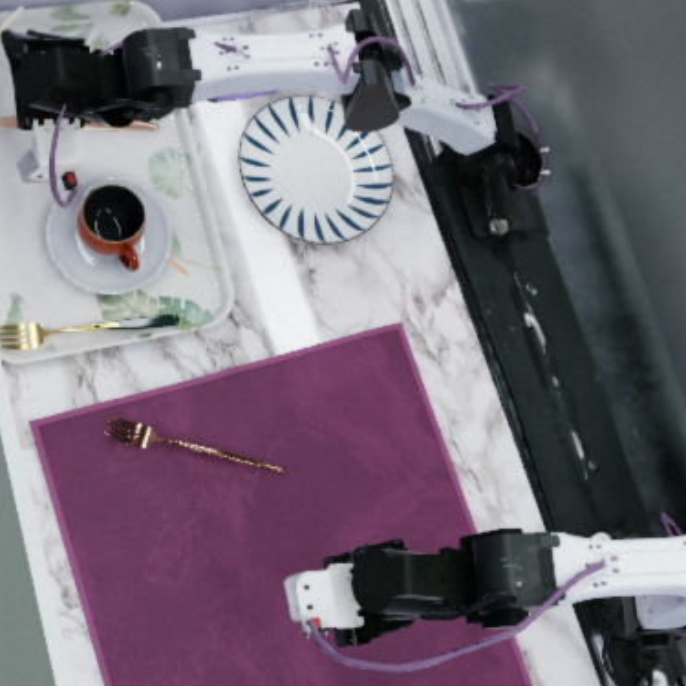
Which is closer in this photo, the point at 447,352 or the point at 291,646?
the point at 291,646

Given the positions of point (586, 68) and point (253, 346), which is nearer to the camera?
point (253, 346)

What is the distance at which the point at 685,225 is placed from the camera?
198.8cm

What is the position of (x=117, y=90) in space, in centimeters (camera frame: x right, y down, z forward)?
(-23.2, -26.1, 147.7)

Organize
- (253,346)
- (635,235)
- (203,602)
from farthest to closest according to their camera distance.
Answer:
(635,235)
(253,346)
(203,602)

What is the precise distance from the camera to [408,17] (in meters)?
1.969

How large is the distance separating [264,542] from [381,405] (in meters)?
0.227

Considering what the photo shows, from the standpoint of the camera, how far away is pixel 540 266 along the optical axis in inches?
75.02

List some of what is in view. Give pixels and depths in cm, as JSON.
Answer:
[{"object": "orange-red cup", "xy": [108, 214], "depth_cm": 174.3}, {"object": "gold fork", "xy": [139, 322], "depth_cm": 172.3}, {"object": "purple napkin", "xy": [169, 624], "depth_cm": 163.9}, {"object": "white plate", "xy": [295, 145], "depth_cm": 185.3}]

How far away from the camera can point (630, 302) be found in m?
1.927

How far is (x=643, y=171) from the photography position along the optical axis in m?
1.996

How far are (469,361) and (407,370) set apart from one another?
87 mm

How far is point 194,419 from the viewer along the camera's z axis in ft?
5.629

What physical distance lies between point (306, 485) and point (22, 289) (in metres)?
0.408

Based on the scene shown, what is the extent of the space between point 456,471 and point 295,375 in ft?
0.762

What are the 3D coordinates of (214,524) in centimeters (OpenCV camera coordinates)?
(-14.8, 20.9, 168.6)

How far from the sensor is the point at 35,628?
459 millimetres

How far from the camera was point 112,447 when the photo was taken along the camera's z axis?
1.679 metres
